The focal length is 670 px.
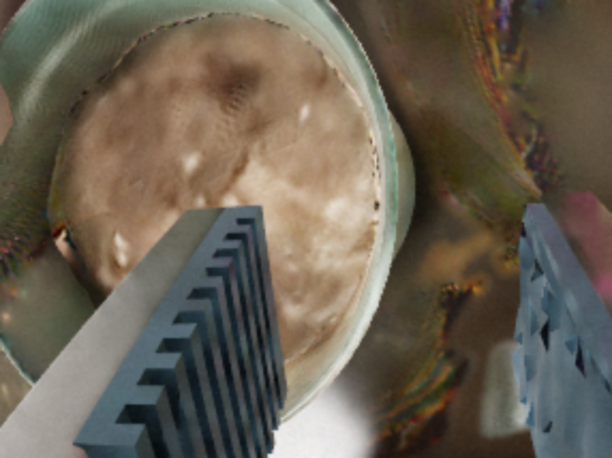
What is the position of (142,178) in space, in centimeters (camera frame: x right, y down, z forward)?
(-3.6, -1.1, 14.4)

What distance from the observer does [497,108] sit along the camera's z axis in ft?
0.596

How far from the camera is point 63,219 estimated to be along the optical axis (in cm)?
15.0

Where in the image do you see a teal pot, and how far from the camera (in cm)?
(33, 311), 13.8 cm

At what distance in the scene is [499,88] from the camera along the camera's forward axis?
18.1cm

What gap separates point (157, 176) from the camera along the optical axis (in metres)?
0.141

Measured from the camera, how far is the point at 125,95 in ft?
0.491

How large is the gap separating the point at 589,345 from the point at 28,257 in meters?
0.130

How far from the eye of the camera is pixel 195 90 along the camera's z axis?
14.5 centimetres

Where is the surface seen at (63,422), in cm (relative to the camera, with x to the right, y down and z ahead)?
(-1.5, 1.2, 3.8)

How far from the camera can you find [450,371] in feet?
0.626

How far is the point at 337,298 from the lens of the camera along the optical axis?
0.437 feet

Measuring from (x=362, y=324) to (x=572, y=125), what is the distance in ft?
0.347
